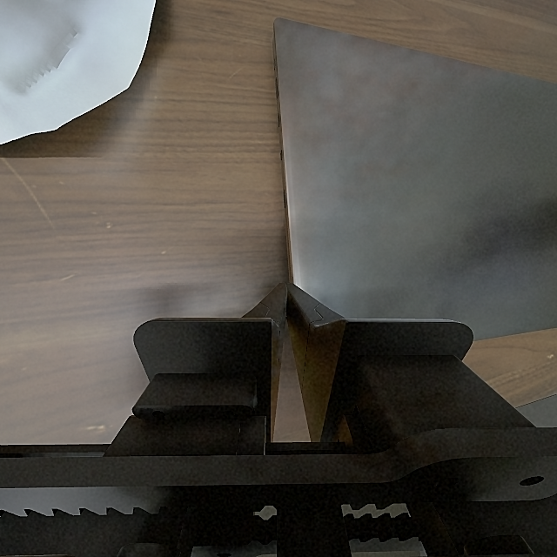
Is the spot at (x=59, y=285) nearer the camera than the spot at (x=238, y=110) is?
yep
Compare the depth of the spot at (x=100, y=280) and the spot at (x=402, y=239). Which is farther?
the spot at (x=402, y=239)
which is deeper the spot at (x=469, y=258) or the spot at (x=31, y=136)
the spot at (x=469, y=258)
Estimate depth: the spot at (x=144, y=217). A rough figure will do.
around 11 centimetres
